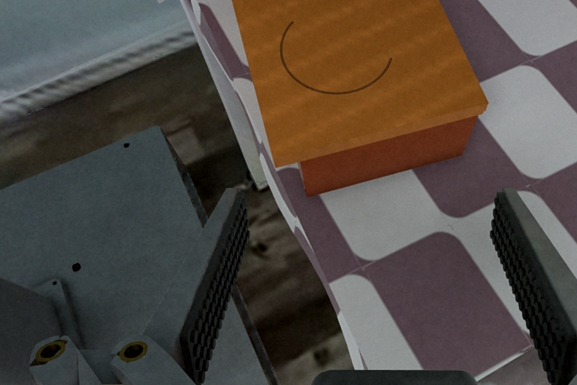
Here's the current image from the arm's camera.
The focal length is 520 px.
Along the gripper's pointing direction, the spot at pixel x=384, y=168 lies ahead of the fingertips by 14.0 cm.
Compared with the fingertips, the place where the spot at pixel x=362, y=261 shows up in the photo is lower.
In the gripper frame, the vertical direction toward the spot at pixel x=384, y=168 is down.
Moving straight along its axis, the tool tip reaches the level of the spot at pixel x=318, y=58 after 14.6 cm.
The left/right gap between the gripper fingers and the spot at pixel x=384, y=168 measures 1.4 cm right.
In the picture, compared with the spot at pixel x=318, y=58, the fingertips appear lower.
